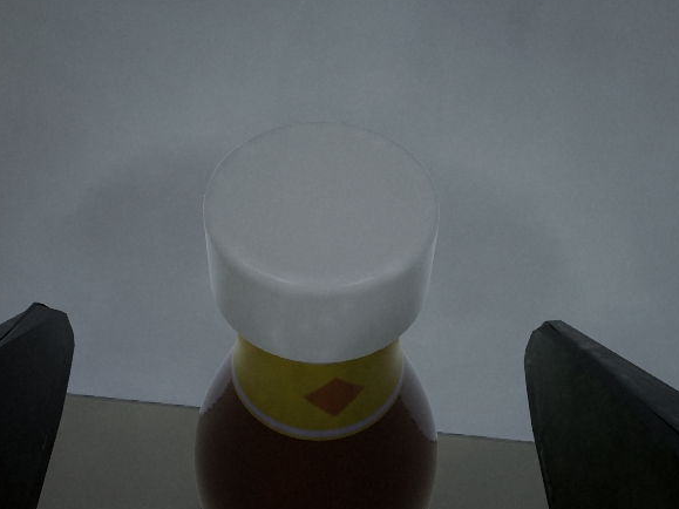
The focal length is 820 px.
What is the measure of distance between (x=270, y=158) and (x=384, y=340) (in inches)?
1.20

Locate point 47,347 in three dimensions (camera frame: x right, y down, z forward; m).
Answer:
(-0.048, 0.015, 0.135)

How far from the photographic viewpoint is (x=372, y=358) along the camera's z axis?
125mm

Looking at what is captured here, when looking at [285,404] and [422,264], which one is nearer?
[422,264]

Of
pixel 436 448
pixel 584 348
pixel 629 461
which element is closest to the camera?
pixel 629 461

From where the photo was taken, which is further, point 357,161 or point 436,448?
point 436,448

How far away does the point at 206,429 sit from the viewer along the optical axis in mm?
153

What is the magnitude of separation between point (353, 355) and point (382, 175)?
0.03 meters

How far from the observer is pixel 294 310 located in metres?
0.11

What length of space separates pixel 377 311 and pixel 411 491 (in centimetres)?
5.7

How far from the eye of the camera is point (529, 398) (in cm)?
14.8

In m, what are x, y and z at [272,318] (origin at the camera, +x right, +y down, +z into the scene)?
(-0.009, 0.008, 0.109)

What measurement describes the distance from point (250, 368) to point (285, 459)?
1.8 cm

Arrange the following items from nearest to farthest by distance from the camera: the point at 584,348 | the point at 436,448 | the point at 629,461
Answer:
1. the point at 629,461
2. the point at 584,348
3. the point at 436,448

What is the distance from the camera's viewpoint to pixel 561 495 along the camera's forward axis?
0.428 ft

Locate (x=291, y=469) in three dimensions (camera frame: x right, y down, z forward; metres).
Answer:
(-0.008, 0.036, 0.139)

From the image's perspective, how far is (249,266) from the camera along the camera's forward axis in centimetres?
10.4

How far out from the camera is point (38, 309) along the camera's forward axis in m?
0.14

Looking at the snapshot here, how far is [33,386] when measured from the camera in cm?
12.8

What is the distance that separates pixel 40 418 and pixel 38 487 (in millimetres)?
11

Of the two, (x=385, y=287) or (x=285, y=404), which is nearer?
(x=385, y=287)

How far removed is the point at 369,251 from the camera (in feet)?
0.35

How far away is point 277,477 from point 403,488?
0.02m
